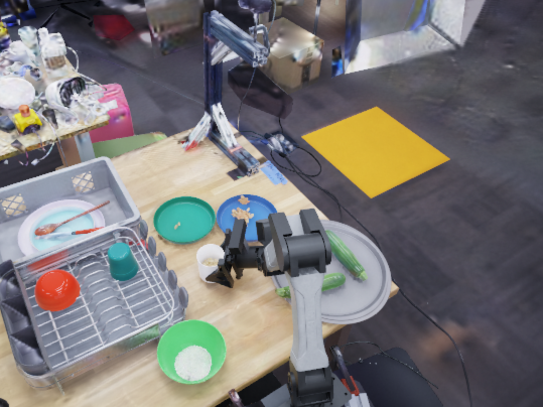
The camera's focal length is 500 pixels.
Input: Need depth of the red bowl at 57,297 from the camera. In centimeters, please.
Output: 117
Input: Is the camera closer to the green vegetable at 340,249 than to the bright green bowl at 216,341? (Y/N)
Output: N
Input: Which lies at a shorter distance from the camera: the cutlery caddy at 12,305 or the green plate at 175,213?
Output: cutlery caddy
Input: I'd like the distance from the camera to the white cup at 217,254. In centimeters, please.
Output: 133
